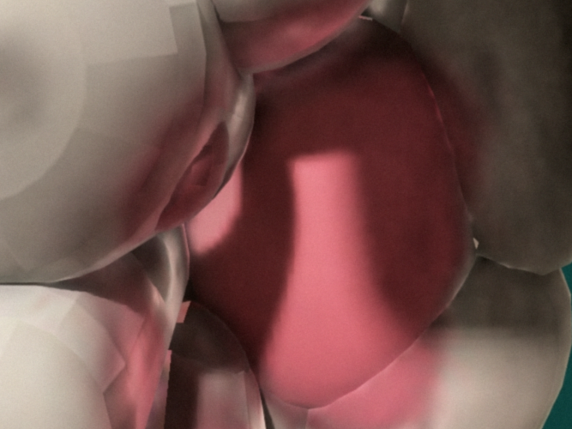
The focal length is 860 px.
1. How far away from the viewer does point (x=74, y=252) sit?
Roughly 2.6 inches from the viewpoint.
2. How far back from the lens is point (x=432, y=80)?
That's 3.6 inches.
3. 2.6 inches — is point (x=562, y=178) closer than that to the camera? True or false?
False.
